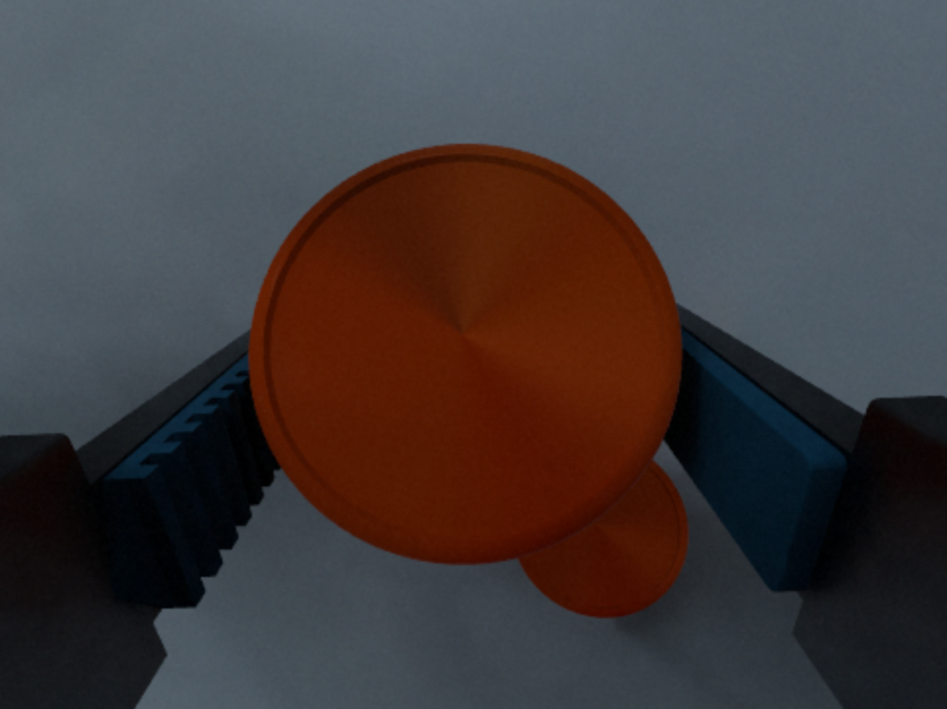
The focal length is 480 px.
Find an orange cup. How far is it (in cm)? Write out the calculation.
Pixel: (489, 298)
Opposite edges: (248, 354), (681, 354)
Apparent span = 681 - 248 = 433 px
True span ≈ 5.2 cm
Depth = focal length · true span / apparent span = 480 · 5.2 / 433 = 5.8 cm
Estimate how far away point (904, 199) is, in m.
0.227
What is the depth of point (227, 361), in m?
0.067
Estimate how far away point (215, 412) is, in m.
0.054
